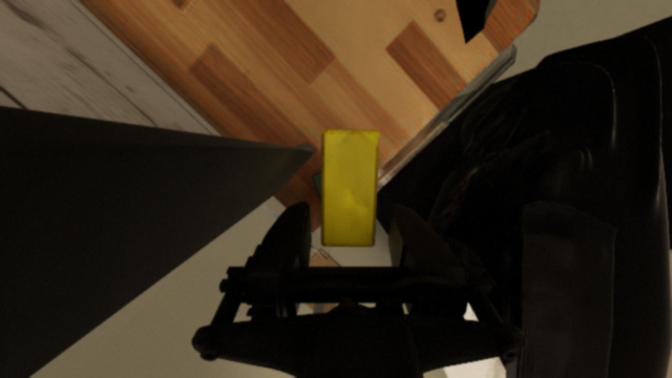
the yellow block at pixel <356, 169> vs pixel <345, 301>, which is further away
Answer: the yellow block at pixel <356, 169>
depth of pixel <347, 161>
Answer: 11.6 cm
Using depth, how far is pixel <615, 164> from the yellow block at pixel <356, 169>?
Answer: 27.1 cm
Which of these two is further from the camera: pixel <615, 164>, pixel <320, 276>?
Answer: pixel <615, 164>
how about pixel <444, 361>, is it farther than 11 cm from the camera
Answer: no
So how far away from us is pixel <253, 336> in this picture?
Answer: 7.1 cm
